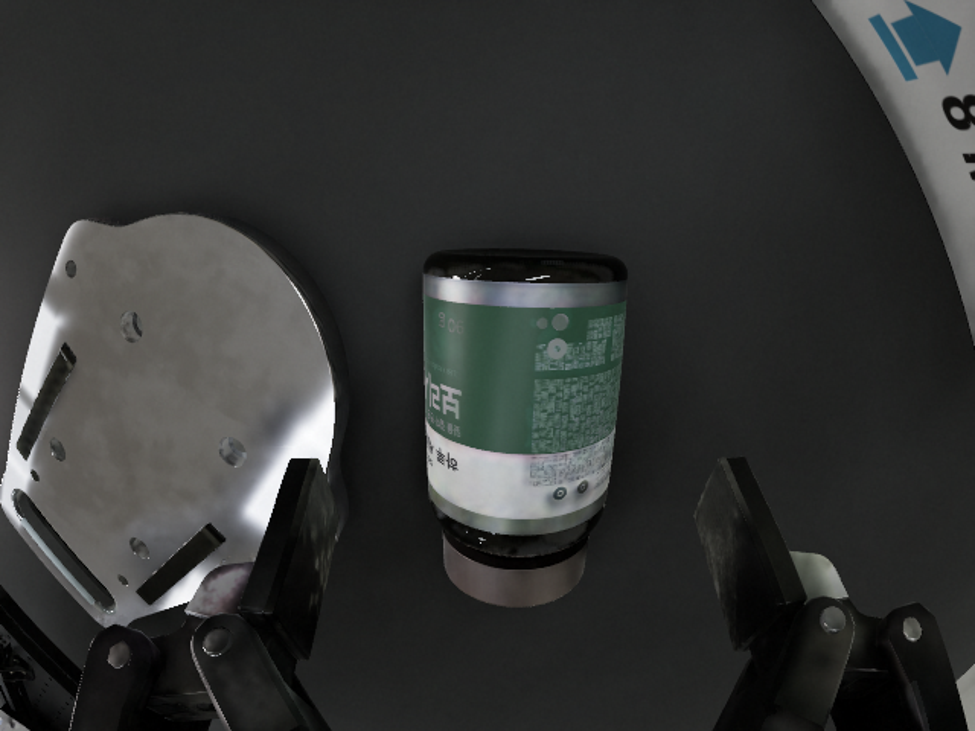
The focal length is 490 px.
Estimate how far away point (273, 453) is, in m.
0.185
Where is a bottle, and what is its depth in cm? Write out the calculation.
Pixel: (506, 445)
Opposite edges: (425, 404), (618, 404)
Size in pixels = 618 − 425 = 193 px
Physical size ≈ 5.8 cm
Distance = focal length × physical size / size in pixels = 490 × 5.8 / 193 = 14.7 cm
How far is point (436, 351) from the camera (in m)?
0.140
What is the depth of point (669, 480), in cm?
20.8
